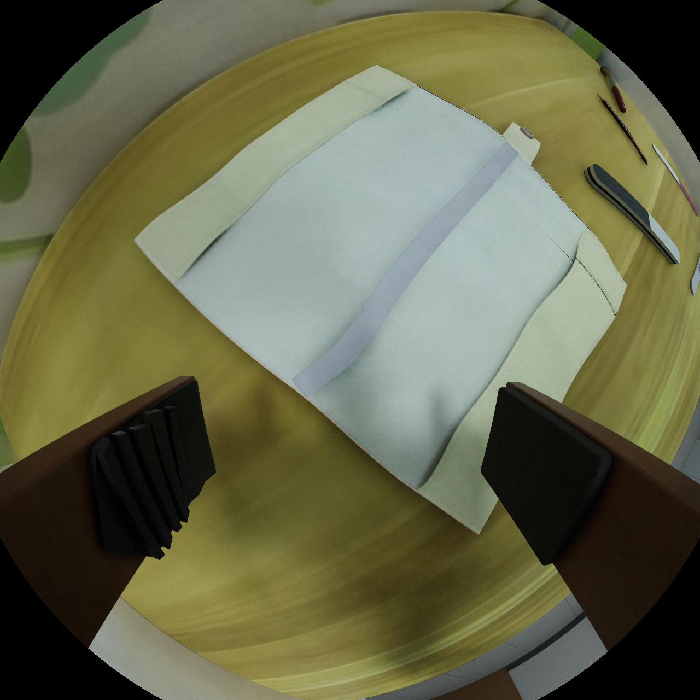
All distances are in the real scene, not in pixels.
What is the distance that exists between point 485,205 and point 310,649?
363mm

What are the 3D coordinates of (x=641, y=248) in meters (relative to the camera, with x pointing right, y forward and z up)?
(0.265, 0.133, 0.092)

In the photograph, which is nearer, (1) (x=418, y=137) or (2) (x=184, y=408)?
(2) (x=184, y=408)

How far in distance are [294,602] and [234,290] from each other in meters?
0.206

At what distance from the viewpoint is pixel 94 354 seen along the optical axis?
12.1 cm

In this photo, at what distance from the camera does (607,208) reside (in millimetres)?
130

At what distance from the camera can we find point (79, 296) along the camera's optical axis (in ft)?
0.388

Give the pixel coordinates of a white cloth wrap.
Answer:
(403, 316)

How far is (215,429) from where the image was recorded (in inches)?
4.95

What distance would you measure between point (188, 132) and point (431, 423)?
0.230 meters

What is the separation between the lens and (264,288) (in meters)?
0.113

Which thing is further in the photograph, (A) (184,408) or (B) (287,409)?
(B) (287,409)

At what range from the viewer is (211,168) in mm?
120

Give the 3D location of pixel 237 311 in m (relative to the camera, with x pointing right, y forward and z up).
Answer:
(-0.048, 0.109, 0.016)

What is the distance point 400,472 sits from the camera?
4.44 inches

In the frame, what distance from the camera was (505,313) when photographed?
0.126m

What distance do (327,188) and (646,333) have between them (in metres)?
0.277
